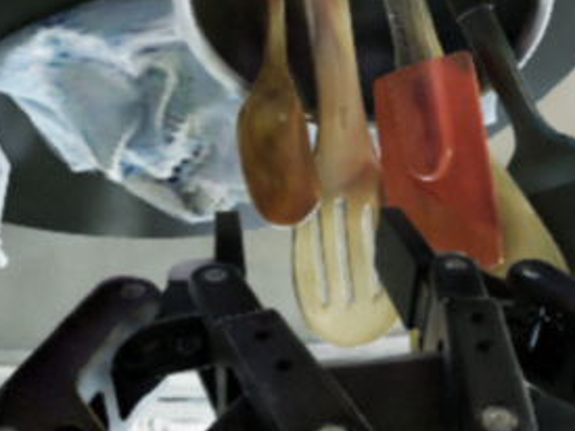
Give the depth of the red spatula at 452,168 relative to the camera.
215 millimeters.
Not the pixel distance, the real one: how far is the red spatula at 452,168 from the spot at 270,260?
806 millimeters.
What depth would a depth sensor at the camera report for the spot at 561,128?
889 millimeters.
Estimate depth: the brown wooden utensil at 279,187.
233 millimeters.
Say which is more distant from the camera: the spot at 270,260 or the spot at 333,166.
The spot at 270,260.
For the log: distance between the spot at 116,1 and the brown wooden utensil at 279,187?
225 millimeters.
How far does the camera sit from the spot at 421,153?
222 millimeters.
